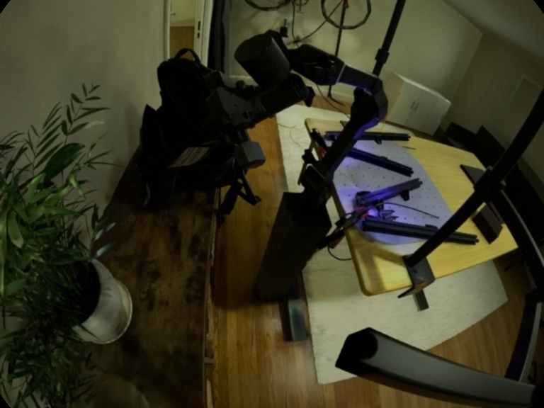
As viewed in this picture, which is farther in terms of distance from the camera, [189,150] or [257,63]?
[189,150]

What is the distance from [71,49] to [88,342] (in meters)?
0.69

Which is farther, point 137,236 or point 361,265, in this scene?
point 137,236

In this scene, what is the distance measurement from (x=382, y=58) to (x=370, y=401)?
1672mm

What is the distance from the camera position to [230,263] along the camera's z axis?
4.471 ft

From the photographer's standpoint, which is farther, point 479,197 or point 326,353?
point 326,353

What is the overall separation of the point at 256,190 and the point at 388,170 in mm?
1213

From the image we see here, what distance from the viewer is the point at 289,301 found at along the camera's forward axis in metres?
1.18

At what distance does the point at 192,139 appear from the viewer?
387mm

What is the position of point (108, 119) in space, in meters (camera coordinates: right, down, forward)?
(-0.523, -0.271, 0.567)

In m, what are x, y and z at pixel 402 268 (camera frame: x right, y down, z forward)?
(0.310, 0.154, 0.467)

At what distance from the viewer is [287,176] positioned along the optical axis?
1.95 meters

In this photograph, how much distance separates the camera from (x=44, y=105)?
0.906 feet

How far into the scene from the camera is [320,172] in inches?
23.44

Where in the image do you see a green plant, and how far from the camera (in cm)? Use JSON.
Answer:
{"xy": [76, 275], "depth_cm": 31.5}

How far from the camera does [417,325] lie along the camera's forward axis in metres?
1.22

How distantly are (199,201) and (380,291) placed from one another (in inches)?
21.64

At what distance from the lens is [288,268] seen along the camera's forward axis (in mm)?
922
